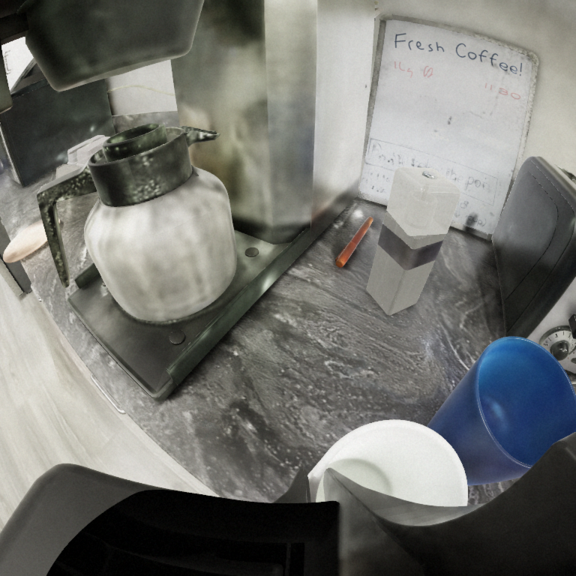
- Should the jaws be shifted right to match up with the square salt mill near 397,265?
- yes
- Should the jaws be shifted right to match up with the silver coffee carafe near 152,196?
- no
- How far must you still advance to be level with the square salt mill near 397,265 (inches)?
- The forward distance from the fingertips along the gripper's pointing direction to the square salt mill near 397,265 is 7.2 inches.
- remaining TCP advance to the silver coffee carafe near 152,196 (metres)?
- The forward offset of the silver coffee carafe near 152,196 from the gripper's fingertips along the approach axis is 0.154 metres.
